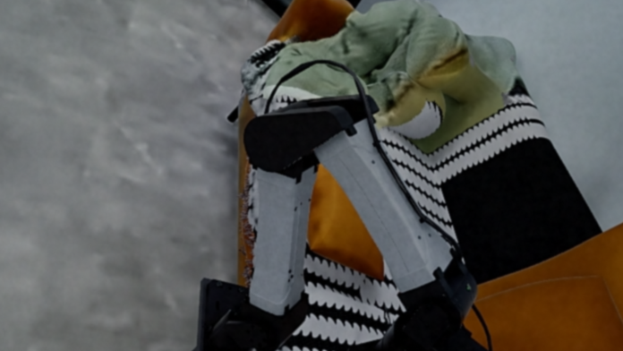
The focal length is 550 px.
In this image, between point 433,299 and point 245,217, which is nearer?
point 433,299

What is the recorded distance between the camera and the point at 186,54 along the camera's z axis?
6.379ft

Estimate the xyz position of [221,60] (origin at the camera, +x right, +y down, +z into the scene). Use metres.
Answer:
(-0.327, -0.419, 2.041)

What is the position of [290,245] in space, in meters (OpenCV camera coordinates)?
(-0.025, 0.084, 0.659)

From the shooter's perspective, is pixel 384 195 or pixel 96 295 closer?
pixel 384 195

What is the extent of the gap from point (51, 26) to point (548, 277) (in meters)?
1.501

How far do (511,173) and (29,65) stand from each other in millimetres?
1305

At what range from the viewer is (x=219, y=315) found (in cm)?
82.1

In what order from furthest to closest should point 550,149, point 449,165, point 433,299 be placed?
point 449,165
point 550,149
point 433,299

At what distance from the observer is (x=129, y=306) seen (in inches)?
48.39

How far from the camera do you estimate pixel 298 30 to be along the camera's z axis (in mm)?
1485

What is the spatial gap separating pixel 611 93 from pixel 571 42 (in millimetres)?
248

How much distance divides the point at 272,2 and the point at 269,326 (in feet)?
6.193

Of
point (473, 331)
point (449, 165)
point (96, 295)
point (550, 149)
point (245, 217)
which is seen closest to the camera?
point (473, 331)

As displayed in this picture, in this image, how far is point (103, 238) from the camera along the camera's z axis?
4.272 ft

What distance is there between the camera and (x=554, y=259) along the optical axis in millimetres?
1105

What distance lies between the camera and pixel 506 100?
1.546 m

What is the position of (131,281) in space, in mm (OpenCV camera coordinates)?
(-408, 241, 1271)

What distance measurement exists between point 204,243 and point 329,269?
491 millimetres

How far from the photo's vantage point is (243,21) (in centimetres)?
231.3

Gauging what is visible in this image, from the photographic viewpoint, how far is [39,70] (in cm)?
152.4

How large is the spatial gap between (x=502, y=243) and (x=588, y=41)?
66.1 centimetres

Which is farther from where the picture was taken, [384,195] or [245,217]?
[245,217]
